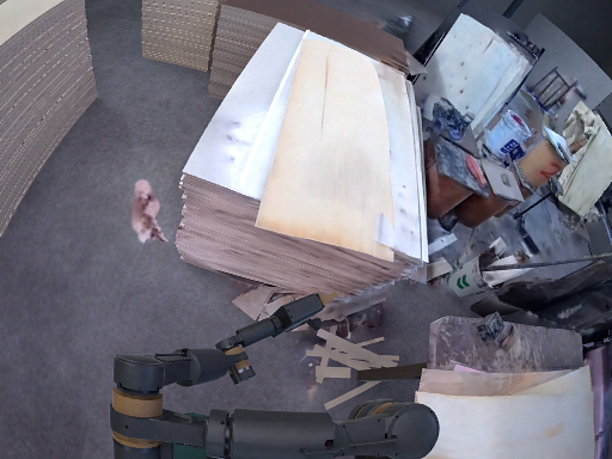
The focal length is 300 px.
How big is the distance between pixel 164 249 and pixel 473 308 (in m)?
2.101

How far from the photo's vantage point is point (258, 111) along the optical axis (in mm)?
1044

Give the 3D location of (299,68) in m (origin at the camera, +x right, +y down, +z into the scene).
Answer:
(-0.030, -0.734, 1.243)

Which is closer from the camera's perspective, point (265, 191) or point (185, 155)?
point (265, 191)

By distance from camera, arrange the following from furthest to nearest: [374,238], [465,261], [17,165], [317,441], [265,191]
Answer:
[465,261] > [17,165] > [374,238] > [265,191] > [317,441]

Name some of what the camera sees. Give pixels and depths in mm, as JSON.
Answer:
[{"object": "cream veneer sheet", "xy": [581, 378], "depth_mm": 886}, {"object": "whitish veneer sheet", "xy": [414, 118], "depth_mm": 1464}, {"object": "tan veneer sheet", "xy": [340, 191], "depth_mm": 970}]

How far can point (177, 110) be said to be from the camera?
76.94 inches

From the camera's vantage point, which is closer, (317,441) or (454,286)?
(317,441)

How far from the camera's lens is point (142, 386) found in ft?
0.903

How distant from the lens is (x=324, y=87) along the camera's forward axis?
122.4 centimetres

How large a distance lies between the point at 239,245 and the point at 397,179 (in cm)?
67.2

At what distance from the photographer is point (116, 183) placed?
1558 mm

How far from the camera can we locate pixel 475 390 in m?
0.735

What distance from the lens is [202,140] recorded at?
2.943 feet

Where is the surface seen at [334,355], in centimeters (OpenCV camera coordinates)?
(15.1, 67.6, 151.5)

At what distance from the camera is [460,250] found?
2.209 metres

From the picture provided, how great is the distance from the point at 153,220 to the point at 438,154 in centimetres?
183.2

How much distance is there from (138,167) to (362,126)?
1367mm
